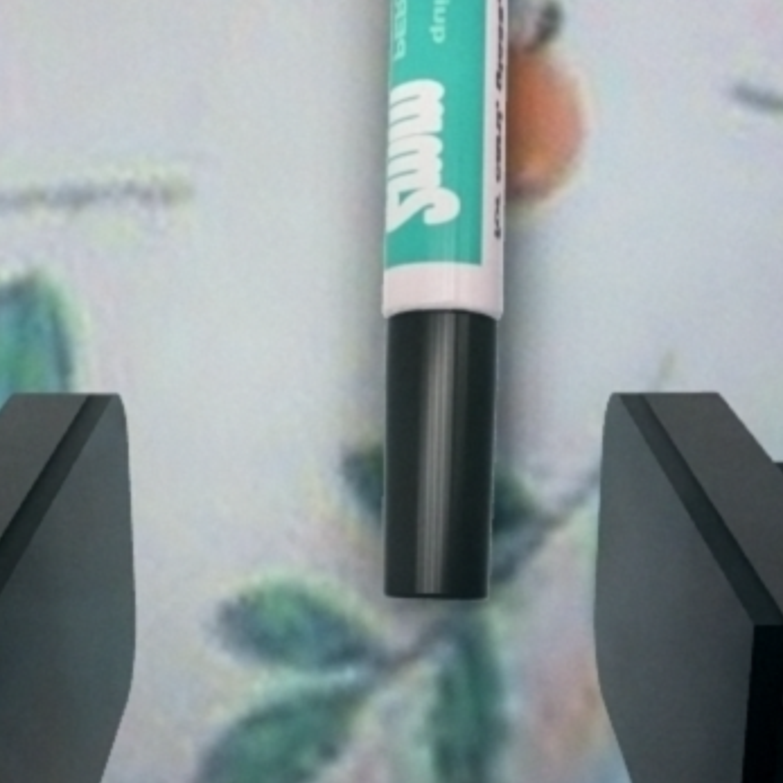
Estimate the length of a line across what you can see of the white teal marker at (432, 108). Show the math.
True size ≈ 1.6 cm
Opposite edges: (388, 108), (504, 110)
Size in the image = √((504 − 388)² + (110 − 108)²) = 116 px
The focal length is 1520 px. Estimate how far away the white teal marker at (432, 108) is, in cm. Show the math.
Distance from the camera = focal length × true size ÷ size in the image = 1520 × 1.6 ÷ 116 = 21.0 cm
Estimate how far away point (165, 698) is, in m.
0.206
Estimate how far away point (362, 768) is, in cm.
20.4
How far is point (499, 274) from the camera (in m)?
0.204
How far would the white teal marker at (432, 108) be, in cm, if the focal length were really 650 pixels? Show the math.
Distance from the camera = focal length × true size ÷ size in the image = 650 × 1.6 ÷ 116 = 9.0 cm
